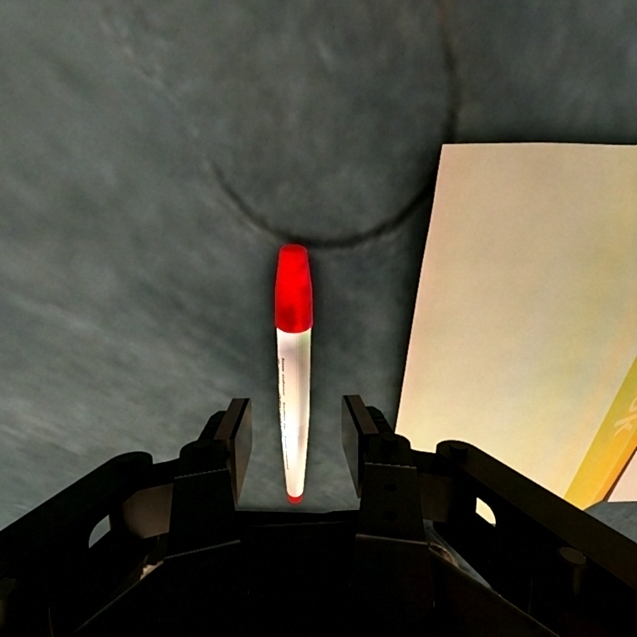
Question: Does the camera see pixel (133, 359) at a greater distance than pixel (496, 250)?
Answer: yes

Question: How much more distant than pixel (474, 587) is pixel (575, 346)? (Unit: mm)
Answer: about 99 mm

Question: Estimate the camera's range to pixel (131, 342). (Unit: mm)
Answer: about 164 mm

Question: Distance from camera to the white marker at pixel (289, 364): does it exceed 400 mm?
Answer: no

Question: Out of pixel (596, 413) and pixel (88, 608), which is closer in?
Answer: pixel (88, 608)

